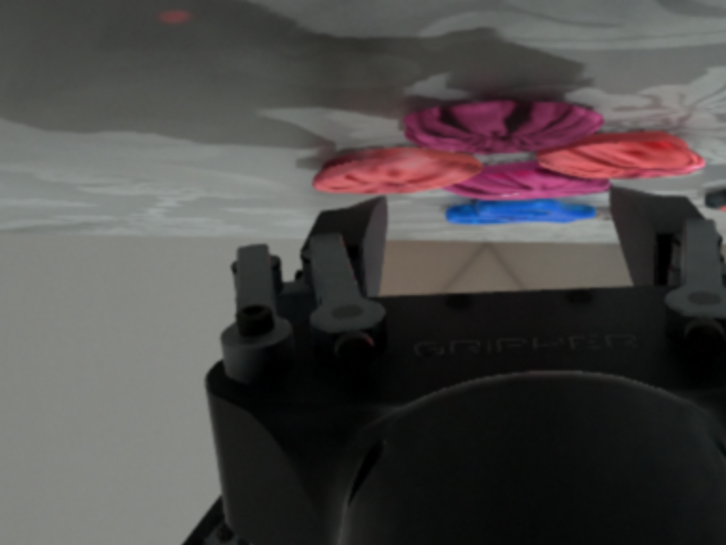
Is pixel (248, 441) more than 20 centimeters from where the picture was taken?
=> no
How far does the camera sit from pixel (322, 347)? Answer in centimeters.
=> 12.7 centimeters
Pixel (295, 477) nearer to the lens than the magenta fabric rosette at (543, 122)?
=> yes
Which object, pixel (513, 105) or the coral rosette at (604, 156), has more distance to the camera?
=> the coral rosette at (604, 156)
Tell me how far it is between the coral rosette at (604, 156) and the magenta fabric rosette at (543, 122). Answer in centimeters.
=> 4.6 centimeters
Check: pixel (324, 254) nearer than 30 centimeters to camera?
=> yes
